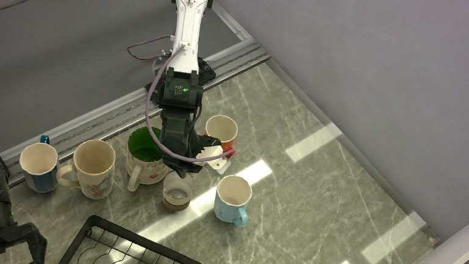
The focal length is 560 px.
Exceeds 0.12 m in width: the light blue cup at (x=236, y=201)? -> no
